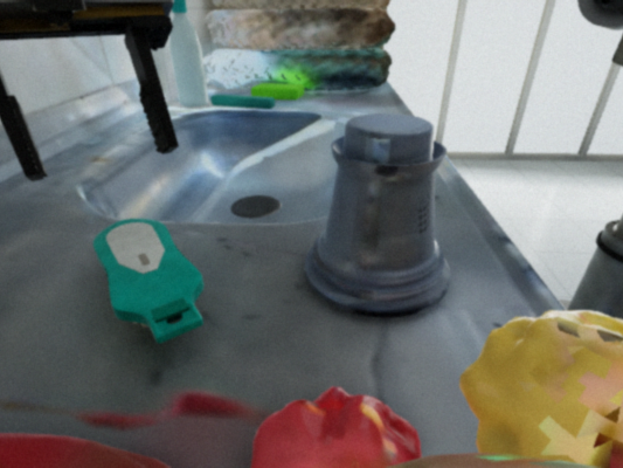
Determine whether the dish soap bottle at (191, 83) is located at a distance greater than 500 mm from the camera.
Answer:
yes
Determine whether the blue-grey plastic cup at (392, 202) is located at a distance greater than 90 mm from the camera.
Answer:
yes
Determine whether the folded rug at (227, 33) is located at a distance greater than 1400 mm from the camera.
Answer:
no
Determine whether the dish sponge at (261, 88) is located at a distance greater than 2000 mm from the camera.
Answer:
no
Determine whether pixel (54, 393) is located at a distance greater than 400 mm from the camera.
Answer:
no
Determine whether pixel (354, 111) is located at a distance greater than 520 mm from the camera.
Answer:
yes
Is the camera more than 100 mm away from pixel (443, 293)?
Answer:
yes
